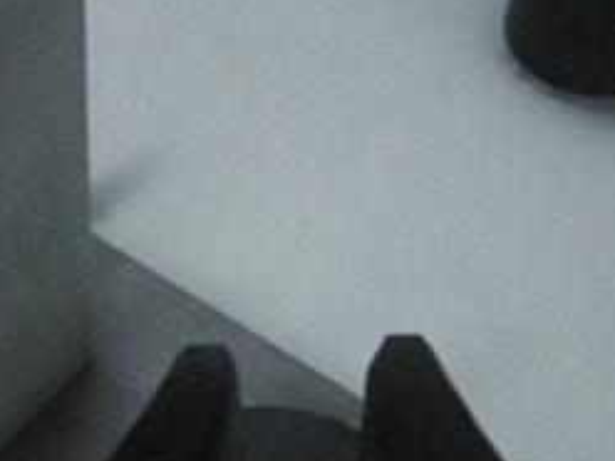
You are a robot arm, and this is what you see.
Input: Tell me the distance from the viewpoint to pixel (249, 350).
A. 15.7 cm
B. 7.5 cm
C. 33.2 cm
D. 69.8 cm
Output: C
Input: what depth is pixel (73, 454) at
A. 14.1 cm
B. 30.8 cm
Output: B
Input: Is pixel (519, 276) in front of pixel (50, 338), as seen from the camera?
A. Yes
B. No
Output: B
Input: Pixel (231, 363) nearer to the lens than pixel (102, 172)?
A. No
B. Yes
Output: B
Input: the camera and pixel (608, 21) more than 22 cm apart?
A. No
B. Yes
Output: B
